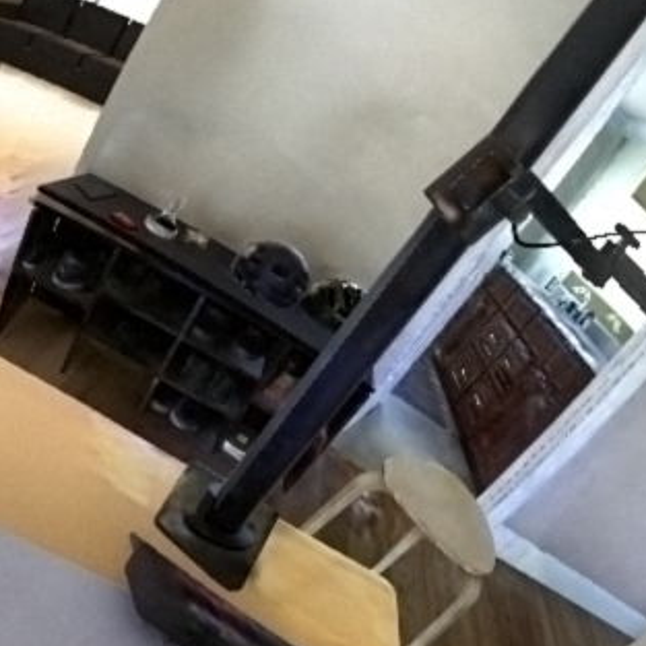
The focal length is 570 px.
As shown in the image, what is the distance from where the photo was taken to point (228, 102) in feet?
5.12

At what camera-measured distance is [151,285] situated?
1.49m

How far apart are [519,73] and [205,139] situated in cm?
92.5

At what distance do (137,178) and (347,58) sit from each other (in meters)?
0.71

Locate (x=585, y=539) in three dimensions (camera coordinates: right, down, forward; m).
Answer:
(1.135, 0.850, 2.101)

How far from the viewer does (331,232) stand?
1700 millimetres

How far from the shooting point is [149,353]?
5.147 feet

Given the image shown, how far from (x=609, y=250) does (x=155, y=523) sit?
464 mm

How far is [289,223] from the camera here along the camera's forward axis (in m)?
1.70

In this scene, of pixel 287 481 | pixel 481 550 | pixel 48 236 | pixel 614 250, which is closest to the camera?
pixel 614 250

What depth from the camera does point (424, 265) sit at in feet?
0.89

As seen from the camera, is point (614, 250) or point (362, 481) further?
point (362, 481)

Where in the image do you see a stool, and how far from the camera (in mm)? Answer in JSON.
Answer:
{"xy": [459, 512], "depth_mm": 1231}

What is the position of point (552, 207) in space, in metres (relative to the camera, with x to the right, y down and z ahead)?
(0.183, -0.099, 0.429)

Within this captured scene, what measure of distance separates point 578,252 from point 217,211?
135.8 cm

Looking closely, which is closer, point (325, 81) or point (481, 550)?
point (481, 550)

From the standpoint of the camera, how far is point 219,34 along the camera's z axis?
1.49 meters

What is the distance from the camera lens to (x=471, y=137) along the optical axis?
157.5 cm
